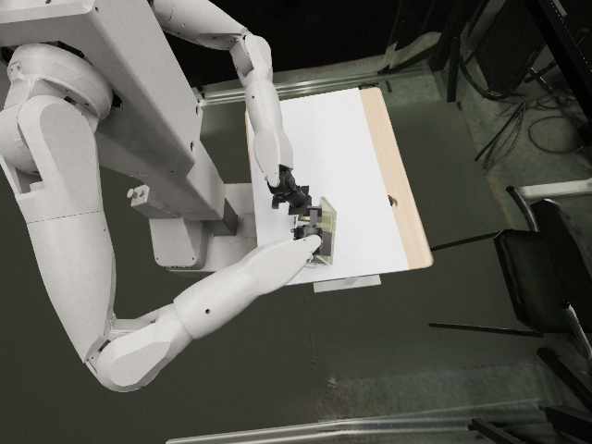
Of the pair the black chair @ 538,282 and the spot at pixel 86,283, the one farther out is the black chair @ 538,282.
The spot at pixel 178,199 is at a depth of 0.996 m.
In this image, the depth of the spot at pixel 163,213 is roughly 1.242 m.
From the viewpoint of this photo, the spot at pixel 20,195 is 0.432 m away.
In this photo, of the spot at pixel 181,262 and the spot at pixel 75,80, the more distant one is the spot at pixel 181,262.
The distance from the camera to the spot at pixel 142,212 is 1.230 m.
